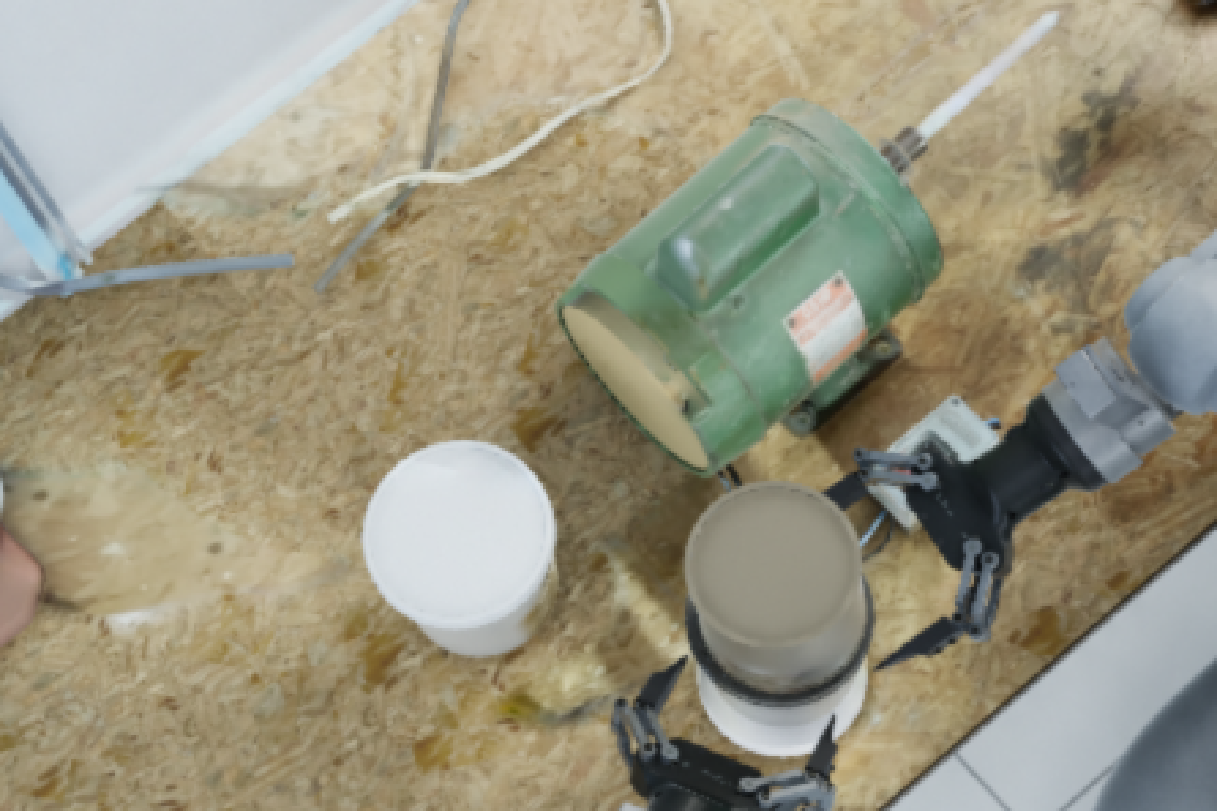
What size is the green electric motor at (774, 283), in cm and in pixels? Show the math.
Actual span ≈ 25.9 cm
Edge pixels: (626, 415), (902, 172)
Apparent span = √((902 - 626)² + (415 - 172)²) = 368 px
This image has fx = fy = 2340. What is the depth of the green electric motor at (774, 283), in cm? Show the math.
Depth = focal length · actual span / apparent span = 2340 · 25.9 / 368 = 164.7 cm
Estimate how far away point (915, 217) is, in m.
1.554
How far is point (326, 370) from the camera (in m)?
1.736
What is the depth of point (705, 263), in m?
1.485
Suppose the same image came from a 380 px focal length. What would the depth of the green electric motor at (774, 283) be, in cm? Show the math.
Depth = focal length · actual span / apparent span = 380 · 25.9 / 368 = 26.7 cm
